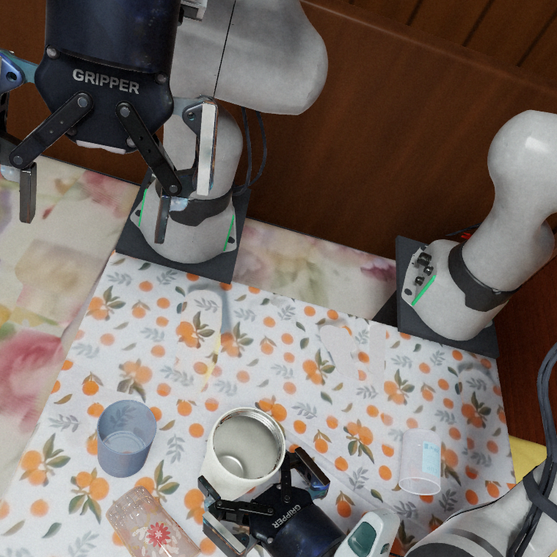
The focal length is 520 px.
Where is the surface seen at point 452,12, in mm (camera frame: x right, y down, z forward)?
(405, -618, 1295)

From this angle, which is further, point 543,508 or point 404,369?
point 404,369

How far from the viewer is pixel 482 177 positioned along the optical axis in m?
1.269

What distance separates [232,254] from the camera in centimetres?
89.3

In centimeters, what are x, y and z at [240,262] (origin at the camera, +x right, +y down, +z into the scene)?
(-9.4, -3.4, 125.4)

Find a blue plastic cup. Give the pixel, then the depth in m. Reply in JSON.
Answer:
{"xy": [116, 445], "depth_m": 0.651}

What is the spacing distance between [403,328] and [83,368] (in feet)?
1.743

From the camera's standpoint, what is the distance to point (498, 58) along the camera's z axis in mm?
1364

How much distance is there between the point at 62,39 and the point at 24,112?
1117 mm

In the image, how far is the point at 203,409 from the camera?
2.368ft

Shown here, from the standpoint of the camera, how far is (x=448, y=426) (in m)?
0.831

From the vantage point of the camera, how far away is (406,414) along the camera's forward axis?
0.821m

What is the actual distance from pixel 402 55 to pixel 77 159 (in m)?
0.824

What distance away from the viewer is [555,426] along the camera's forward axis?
4.458 ft

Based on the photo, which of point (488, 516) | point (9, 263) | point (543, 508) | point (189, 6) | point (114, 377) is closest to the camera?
point (189, 6)

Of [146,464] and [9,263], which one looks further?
[9,263]

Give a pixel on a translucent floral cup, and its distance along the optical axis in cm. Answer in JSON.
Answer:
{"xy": [153, 555], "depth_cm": 53.8}

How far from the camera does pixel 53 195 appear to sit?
120.6cm

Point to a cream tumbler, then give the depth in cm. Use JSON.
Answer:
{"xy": [256, 443], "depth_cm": 63.7}

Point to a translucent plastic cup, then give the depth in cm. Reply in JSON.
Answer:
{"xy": [420, 450], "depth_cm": 72.7}

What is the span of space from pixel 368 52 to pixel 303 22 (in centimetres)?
49.4
